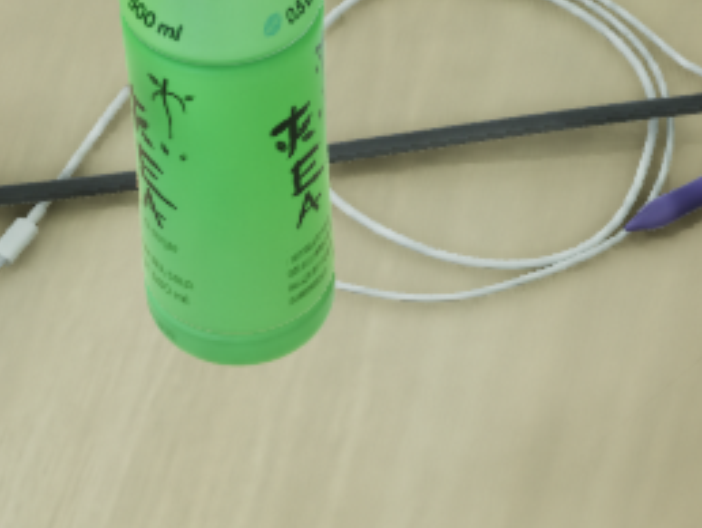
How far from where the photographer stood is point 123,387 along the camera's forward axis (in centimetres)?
152.5

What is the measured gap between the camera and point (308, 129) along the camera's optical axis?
4.003 feet

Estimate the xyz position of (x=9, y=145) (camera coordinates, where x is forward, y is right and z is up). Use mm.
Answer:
(1614, -148, 51)

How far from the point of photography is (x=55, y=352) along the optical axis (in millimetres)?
1538

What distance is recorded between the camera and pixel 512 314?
61.10 inches

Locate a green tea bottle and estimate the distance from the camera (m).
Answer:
[219, 145], 1.205 m

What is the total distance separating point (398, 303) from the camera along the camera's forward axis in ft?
5.104

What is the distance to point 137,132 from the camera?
122.9 centimetres

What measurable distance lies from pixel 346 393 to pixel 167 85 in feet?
1.165

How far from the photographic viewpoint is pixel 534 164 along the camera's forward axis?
1.608 metres

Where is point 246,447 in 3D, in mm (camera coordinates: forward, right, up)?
(1505, -42, -74)

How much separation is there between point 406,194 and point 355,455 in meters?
0.144

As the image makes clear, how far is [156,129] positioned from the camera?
1.212 metres
